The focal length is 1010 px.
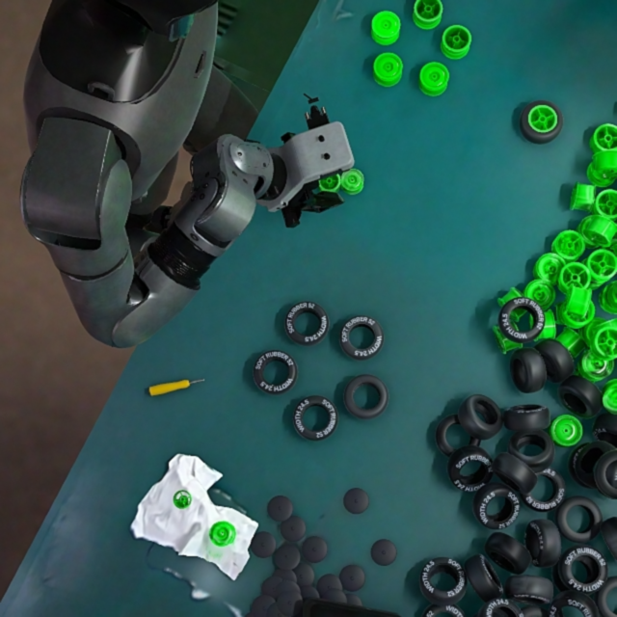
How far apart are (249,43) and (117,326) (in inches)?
45.45

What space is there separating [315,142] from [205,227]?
0.509 ft

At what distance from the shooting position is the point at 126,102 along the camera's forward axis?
0.82 m

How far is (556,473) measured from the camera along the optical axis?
3.567 ft

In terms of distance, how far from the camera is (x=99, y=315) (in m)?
0.94

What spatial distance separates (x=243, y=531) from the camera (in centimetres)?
110.4

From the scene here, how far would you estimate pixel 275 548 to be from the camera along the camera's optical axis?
1.10m

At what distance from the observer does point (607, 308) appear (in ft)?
3.73

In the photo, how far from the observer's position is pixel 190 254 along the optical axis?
95.7 cm

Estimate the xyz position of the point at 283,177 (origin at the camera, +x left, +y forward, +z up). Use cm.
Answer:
(2.5, 103.5, 13.4)

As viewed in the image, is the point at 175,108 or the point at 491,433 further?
the point at 491,433

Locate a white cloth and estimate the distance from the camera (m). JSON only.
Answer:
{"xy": [158, 504], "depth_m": 1.115}

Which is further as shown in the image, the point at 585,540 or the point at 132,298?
the point at 585,540

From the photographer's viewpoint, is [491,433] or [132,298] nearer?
[132,298]

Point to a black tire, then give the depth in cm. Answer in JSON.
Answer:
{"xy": [479, 564], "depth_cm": 105.1}

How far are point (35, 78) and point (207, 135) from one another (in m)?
0.48

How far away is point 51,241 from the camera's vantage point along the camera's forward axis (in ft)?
2.90

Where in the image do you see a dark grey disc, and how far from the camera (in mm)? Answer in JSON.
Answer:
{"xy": [291, 529], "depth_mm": 1103}

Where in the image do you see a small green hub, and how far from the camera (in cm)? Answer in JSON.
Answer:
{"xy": [352, 186], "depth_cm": 116.5}

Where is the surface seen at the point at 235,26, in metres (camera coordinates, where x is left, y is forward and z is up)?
(0.143, 1.989, 0.554)

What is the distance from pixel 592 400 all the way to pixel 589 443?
47 mm

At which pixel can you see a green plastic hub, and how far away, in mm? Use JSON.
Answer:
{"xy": [428, 84], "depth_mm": 1182}
